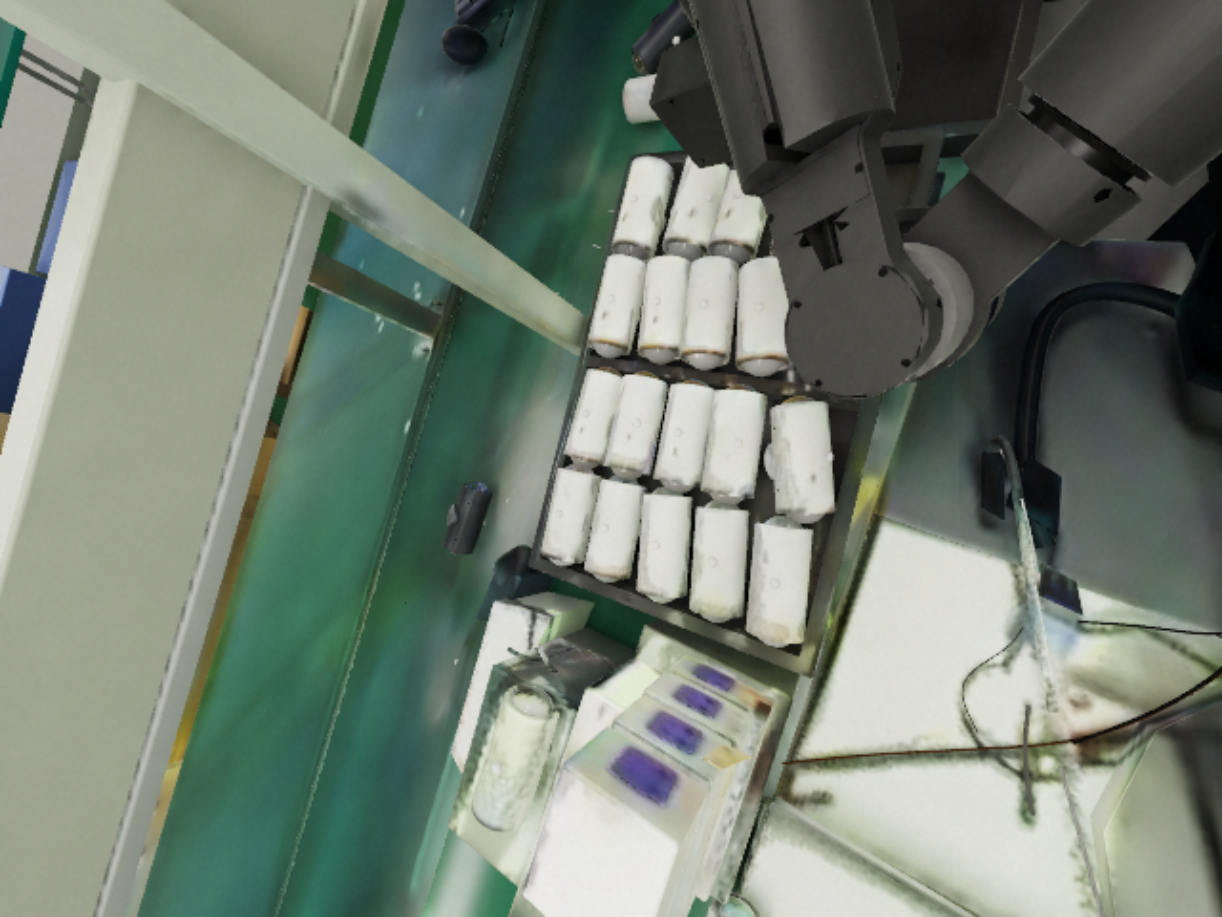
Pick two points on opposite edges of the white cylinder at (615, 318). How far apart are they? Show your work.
True span: about 11.8 cm
Edge pixels: (607, 356), (631, 254)
Span in pixels = sqrt((631 - 607)^2 + (356 - 254)^2) = 105 px
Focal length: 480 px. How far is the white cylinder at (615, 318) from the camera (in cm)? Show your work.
Distance from the camera = focal length * true span / span in pixels = 480 * 11.8 / 105 = 53.9 cm
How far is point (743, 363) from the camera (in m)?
0.491
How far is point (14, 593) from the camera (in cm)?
25.5
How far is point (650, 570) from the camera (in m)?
0.492
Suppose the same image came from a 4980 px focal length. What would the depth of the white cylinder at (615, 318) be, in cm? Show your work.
Distance from the camera = focal length * true span / span in pixels = 4980 * 11.8 / 105 = 559.7 cm
